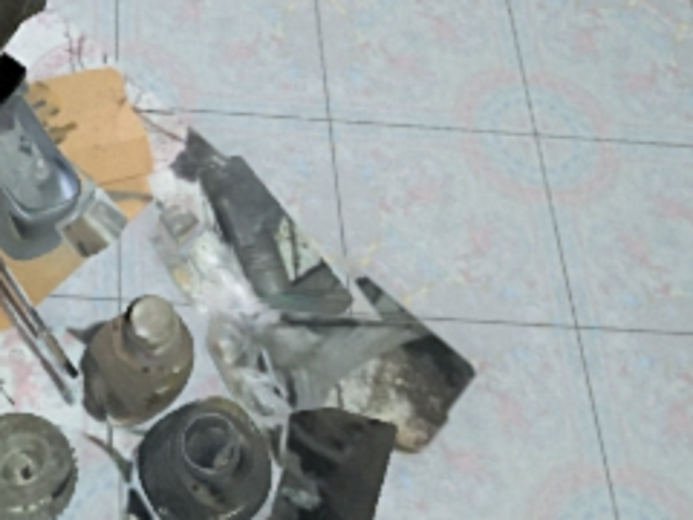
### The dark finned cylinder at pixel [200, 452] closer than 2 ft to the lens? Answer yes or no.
No.

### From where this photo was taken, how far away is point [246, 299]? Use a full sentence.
The camera sees point [246, 299] at a depth of 5.5 ft.

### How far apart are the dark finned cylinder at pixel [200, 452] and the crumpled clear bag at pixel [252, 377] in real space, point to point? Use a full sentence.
The dark finned cylinder at pixel [200, 452] and the crumpled clear bag at pixel [252, 377] sit about 0.5 ft from each other.

